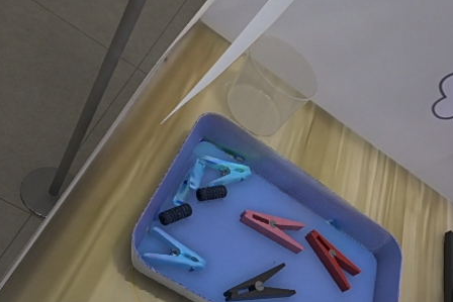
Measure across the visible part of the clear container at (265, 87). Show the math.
Actual size ≈ 10.3 cm
Edges: (235, 118), (300, 53)
Size in the image = sqrt((300 - 235)^2 + (118 - 53)^2) = 92 px
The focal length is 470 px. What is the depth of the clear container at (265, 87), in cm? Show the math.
Depth = focal length * actual size / size in the image = 470 * 10.3 / 92 = 52.6 cm
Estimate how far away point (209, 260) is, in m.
0.424
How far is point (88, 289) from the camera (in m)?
0.357
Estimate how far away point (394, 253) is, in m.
0.533
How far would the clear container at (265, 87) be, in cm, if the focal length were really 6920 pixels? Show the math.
Depth = focal length * actual size / size in the image = 6920 * 10.3 / 92 = 774.7 cm
